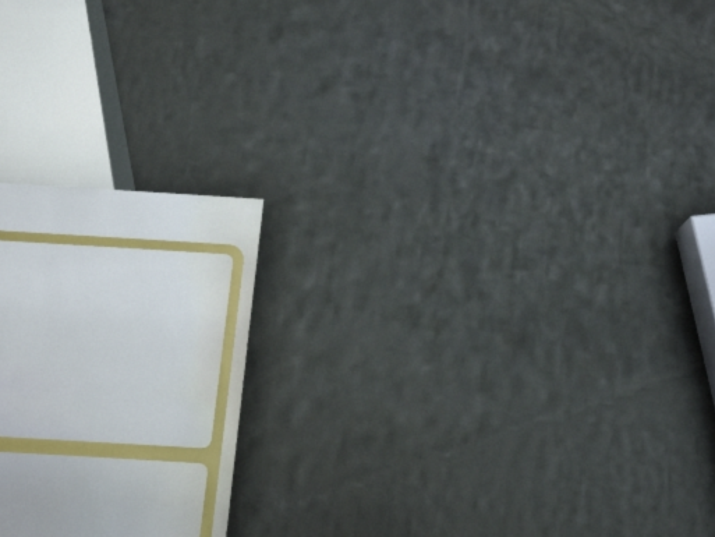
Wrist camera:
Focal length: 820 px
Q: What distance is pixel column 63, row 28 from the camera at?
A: 22.8 centimeters.
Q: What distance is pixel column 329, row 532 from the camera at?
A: 18.6 centimeters.
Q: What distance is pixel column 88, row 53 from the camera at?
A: 22.5 centimeters.
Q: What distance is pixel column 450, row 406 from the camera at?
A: 19.6 centimeters.
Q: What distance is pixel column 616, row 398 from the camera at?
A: 19.6 centimeters.
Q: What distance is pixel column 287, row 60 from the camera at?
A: 22.7 centimeters.
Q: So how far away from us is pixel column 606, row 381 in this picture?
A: 19.8 centimeters.
